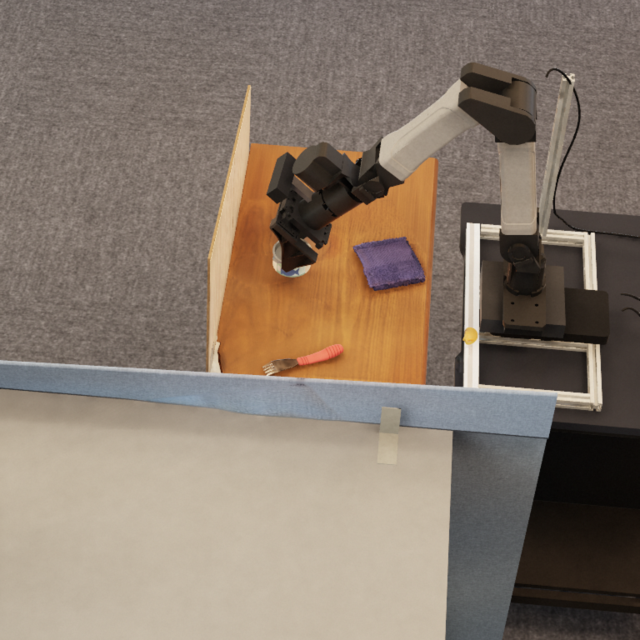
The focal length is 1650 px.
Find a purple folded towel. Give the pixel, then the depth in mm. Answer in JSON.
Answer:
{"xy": [396, 260], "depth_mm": 2852}

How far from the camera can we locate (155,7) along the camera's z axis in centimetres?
454.4

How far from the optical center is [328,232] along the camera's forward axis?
274.6 centimetres

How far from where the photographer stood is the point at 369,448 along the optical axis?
2.562m

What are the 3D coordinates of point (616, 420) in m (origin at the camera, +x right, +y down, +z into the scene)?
(0.484, 0.164, 2.694)

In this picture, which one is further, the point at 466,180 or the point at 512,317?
the point at 466,180

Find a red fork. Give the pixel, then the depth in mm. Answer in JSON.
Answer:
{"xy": [325, 356], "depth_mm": 2701}

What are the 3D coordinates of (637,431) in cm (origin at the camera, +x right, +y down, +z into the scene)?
(51.9, 18.2, 268.7)

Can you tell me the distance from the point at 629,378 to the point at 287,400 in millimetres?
602

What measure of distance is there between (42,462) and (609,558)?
1173 millimetres

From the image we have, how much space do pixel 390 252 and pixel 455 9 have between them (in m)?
1.889

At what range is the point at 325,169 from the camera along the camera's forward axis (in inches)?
103.03

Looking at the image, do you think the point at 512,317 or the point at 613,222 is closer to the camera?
the point at 512,317

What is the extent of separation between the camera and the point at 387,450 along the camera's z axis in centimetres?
255.8

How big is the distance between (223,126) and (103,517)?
1923mm

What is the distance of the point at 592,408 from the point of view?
270.2 centimetres

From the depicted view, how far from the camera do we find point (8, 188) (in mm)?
4018

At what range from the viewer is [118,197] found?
4009 millimetres

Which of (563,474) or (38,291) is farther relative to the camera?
(38,291)
